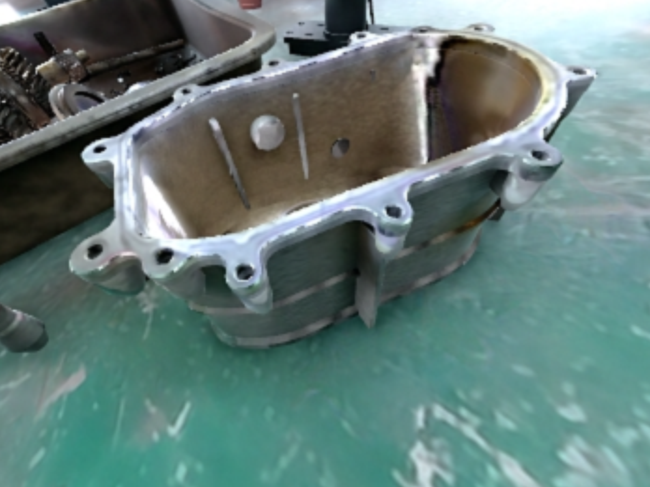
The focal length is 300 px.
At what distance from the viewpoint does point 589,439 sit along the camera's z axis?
0.183 meters

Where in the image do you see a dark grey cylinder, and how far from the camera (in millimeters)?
(10,333), 177 millimeters

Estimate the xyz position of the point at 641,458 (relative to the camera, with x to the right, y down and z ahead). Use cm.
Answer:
(16.6, 11.5, 17.7)

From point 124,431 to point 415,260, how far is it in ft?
0.743

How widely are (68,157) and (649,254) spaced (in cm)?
48.5

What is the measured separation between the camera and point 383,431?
0.187 meters

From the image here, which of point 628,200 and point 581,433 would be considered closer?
point 581,433

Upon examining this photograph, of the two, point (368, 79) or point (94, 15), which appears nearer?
point (368, 79)

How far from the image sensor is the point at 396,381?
20.3 cm

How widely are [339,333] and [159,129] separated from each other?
0.610 ft

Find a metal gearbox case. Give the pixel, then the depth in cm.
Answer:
[316,150], 26.1 cm

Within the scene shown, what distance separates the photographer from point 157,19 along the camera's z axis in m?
0.534

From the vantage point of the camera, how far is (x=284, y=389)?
0.202 metres

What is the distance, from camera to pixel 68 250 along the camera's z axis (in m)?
0.282

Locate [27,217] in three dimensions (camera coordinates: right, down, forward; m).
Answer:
(-0.288, -0.025, 0.260)

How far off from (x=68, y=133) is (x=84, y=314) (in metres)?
0.153

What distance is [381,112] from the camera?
0.860ft

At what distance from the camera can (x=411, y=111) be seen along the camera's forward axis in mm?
262

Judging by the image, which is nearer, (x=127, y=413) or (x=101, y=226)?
(x=127, y=413)
